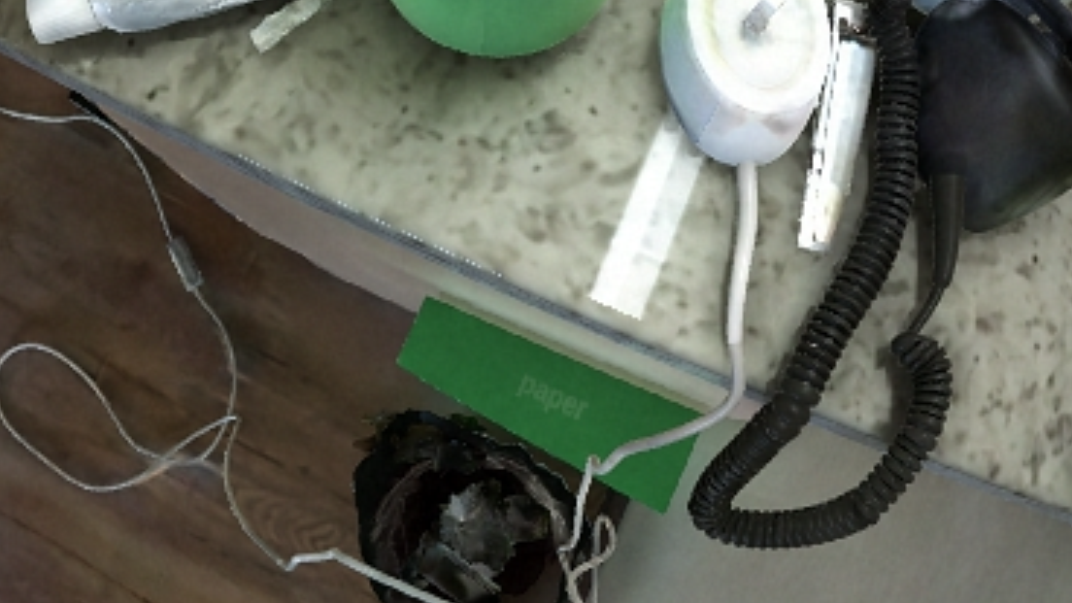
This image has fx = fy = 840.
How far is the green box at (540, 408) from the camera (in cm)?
65.2
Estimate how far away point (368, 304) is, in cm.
104.7
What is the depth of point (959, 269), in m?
0.232
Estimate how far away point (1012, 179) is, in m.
0.216
